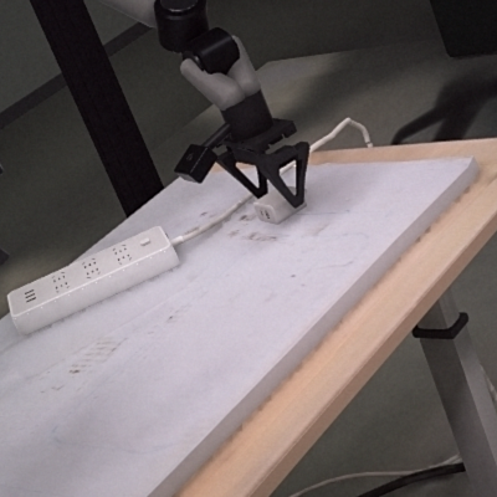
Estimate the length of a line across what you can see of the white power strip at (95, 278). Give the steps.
Real span ≈ 23.4 cm
Opposite edges: (11, 317), (183, 238)
Span in pixels = √((183 − 11)² + (317 − 238)²) = 189 px
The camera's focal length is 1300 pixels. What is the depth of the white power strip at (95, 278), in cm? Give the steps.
Distance = focal length × real span / span in pixels = 1300 × 23.4 / 189 = 161.0 cm
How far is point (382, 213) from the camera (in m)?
1.528
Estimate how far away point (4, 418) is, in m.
1.406
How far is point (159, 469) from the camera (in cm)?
119.7
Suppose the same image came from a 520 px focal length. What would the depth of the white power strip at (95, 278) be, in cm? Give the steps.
Distance = focal length × real span / span in pixels = 520 × 23.4 / 189 = 64.4 cm
